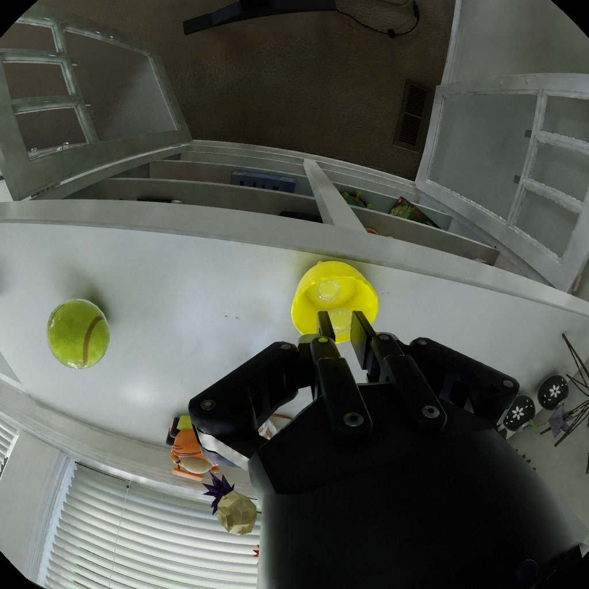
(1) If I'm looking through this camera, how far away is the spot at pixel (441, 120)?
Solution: 0.821 meters
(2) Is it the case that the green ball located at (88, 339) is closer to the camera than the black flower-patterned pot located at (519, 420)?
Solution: yes
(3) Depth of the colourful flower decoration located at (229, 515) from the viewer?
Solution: 0.160 meters
